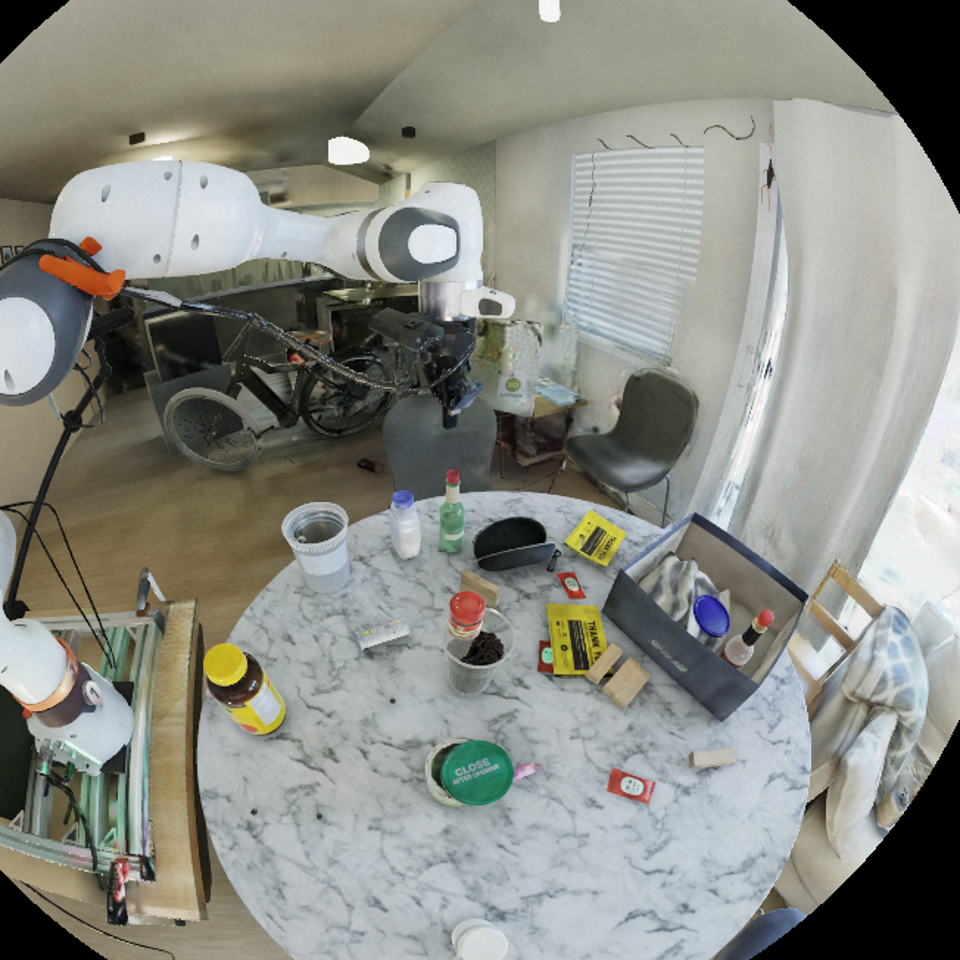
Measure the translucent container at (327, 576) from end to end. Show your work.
Physical span ≈ 16.5 cm
Edge pixels: (313, 502), (316, 591)
Span in the image = sqrt((316 - 313)^2 + (591 - 502)^2) = 89 px
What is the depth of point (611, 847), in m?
0.311
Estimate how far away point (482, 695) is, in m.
0.535
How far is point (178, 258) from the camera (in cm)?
25.7
